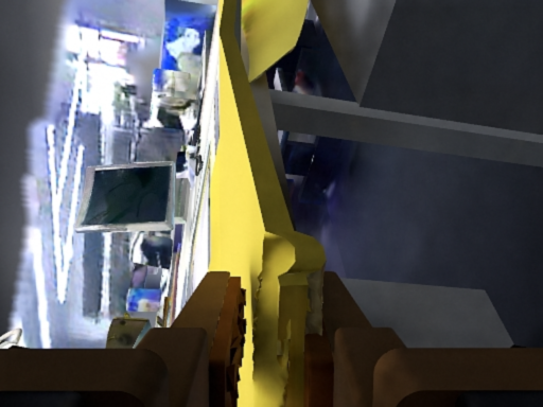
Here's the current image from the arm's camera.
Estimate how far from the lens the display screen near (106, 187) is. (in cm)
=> roughly 115.9 cm
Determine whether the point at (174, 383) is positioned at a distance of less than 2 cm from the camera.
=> no
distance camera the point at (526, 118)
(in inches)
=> roughly 25.2 in
